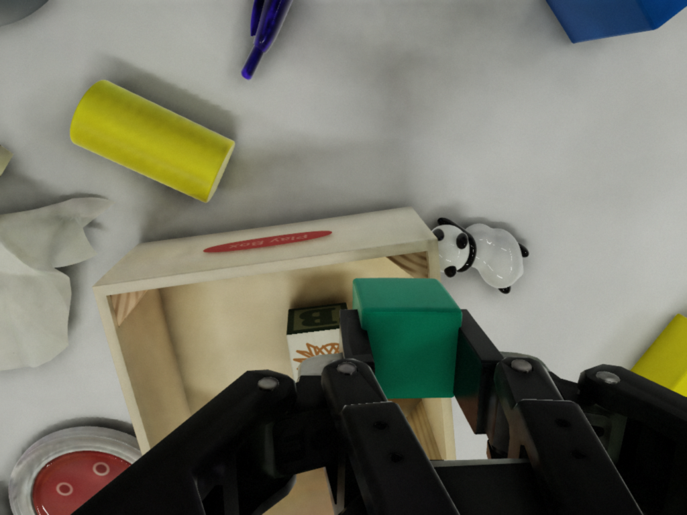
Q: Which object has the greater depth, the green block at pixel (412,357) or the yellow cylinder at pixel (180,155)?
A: Farther: the yellow cylinder
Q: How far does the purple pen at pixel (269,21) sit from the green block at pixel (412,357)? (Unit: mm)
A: Close to 151 mm.
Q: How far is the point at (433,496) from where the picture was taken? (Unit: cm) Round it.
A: 8 cm, roughly.
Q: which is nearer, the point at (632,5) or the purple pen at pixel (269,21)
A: That's the point at (632,5).
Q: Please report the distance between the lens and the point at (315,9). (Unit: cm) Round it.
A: I'd say 23 cm.
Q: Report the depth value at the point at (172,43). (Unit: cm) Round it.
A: 23 cm from the camera.
